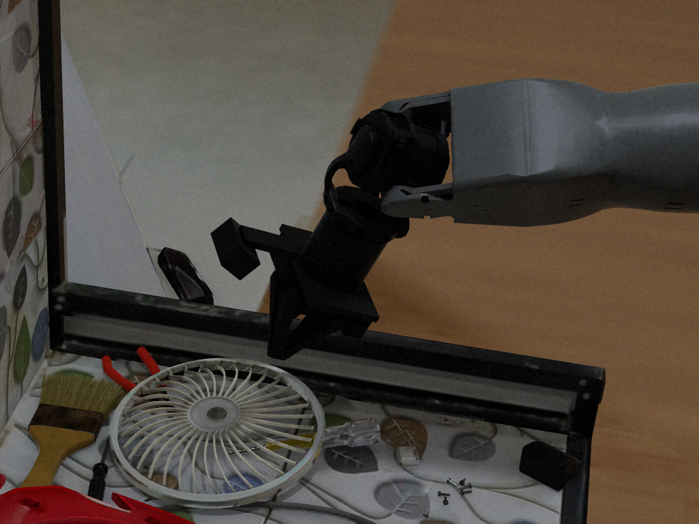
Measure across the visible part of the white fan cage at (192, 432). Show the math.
Real size ≈ 19.1 cm
Edge pixels: (109, 432), (324, 432)
Size in the image = 324 − 109 = 215 px
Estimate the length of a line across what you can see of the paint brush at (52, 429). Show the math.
Real size ≈ 6.1 cm
Edge pixels: (30, 422), (95, 442)
Size in the image = √((95 − 30)² + (442 − 422)²) = 68 px
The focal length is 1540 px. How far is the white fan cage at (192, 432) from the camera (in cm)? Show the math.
Distance = focal length × real size / size in the image = 1540 × 19.1 / 215 = 136.8 cm
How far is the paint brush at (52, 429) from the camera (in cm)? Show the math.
Distance = focal length × real size / size in the image = 1540 × 6.1 / 68 = 138.1 cm
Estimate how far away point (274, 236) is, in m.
1.252
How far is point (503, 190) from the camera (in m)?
1.178
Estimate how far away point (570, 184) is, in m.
1.174
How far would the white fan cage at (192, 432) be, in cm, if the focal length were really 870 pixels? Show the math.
Distance = focal length × real size / size in the image = 870 × 19.1 / 215 = 77.3 cm
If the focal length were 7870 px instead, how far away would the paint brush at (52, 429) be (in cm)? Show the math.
Distance = focal length × real size / size in the image = 7870 × 6.1 / 68 = 706.0 cm
